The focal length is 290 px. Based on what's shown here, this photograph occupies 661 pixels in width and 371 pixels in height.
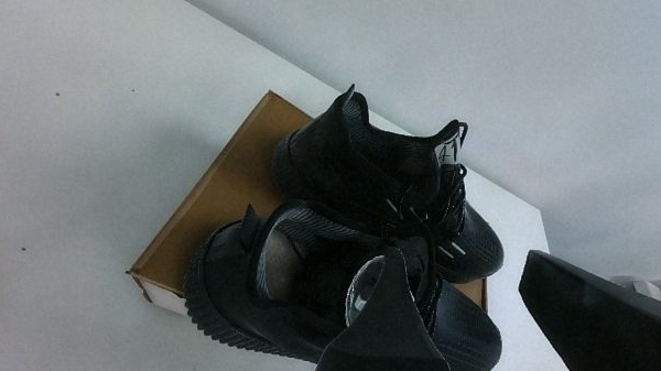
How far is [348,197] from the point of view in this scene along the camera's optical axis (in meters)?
0.240

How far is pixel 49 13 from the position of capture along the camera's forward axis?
41.3 centimetres

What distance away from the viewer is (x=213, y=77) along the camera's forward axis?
0.466 meters

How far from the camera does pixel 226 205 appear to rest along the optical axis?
24.5 cm

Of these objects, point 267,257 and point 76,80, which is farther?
point 76,80

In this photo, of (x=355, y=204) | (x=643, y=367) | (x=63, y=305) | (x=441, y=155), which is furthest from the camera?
(x=63, y=305)

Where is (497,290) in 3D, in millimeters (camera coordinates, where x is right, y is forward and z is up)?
(307, 487, -191)

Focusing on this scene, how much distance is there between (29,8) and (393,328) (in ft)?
1.872

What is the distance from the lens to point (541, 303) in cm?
9.6

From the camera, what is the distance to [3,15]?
38.9 cm

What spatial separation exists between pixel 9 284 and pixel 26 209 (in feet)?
0.228

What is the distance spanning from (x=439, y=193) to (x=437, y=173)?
19 mm

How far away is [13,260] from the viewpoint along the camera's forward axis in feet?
0.926

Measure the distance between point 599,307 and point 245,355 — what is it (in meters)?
0.318

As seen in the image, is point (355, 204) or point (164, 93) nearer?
point (355, 204)

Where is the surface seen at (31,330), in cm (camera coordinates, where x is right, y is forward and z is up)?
(-24.4, 26.4, -12.1)

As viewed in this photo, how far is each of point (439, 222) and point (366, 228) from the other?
0.284ft

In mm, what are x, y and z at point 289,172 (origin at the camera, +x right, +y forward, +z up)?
(-32, 249, 11)

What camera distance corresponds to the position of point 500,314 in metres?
0.463

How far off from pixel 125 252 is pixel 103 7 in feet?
1.189

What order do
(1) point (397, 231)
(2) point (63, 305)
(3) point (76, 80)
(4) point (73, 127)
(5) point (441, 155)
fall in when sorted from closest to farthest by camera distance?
(1) point (397, 231)
(5) point (441, 155)
(2) point (63, 305)
(4) point (73, 127)
(3) point (76, 80)

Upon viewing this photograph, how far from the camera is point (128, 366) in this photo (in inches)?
10.72
